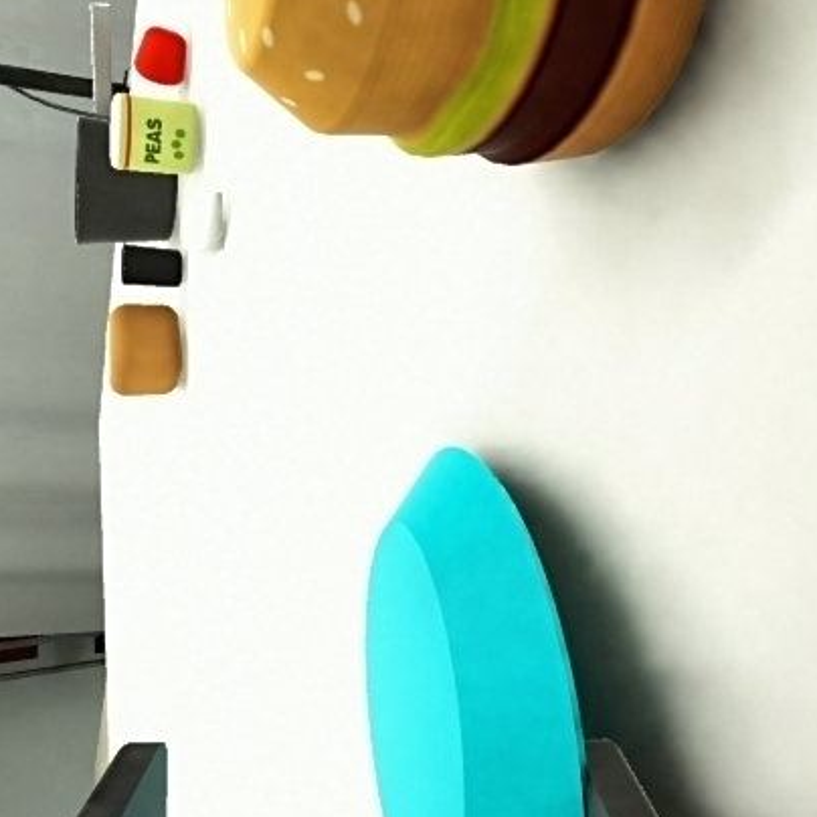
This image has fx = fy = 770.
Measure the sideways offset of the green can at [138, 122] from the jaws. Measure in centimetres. 14.4 centimetres to the left
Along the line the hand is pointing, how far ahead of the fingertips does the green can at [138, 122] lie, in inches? 13.1 inches
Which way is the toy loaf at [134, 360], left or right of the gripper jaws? left
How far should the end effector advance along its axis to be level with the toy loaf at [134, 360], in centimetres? 39.2 centimetres
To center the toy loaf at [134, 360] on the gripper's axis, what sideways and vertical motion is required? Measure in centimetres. 16.3 centimetres to the left, 6.1 centimetres up
